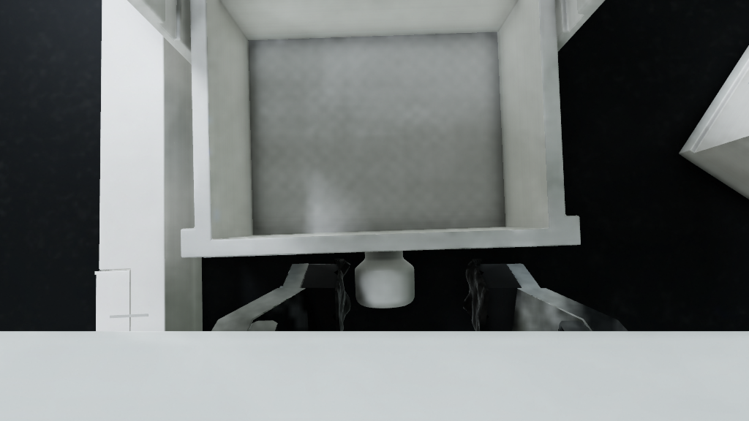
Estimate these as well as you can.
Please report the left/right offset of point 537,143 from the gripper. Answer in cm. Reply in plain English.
The left-right offset of point 537,143 with respect to the end effector is 3.7 centimetres to the right.
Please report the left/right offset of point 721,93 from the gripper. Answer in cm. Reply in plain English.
The left-right offset of point 721,93 with respect to the end effector is 11.9 centimetres to the right.
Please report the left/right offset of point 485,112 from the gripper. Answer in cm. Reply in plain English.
The left-right offset of point 485,112 with respect to the end effector is 3.1 centimetres to the right.
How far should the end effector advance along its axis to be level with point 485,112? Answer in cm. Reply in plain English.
Depth-wise, along the approach, point 485,112 lies in front of the fingers by 4.4 centimetres.
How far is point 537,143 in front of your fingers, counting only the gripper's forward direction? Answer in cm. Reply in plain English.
Measured along the approach axis, the fingertips are short of point 537,143 by 0.6 centimetres.
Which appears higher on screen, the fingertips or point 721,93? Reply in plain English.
Point 721,93 is higher in the photo.
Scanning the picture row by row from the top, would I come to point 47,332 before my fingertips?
No.
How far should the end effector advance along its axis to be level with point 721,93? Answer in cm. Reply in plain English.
The fingertips would draw even with point 721,93 after a forward move of 4.9 centimetres.
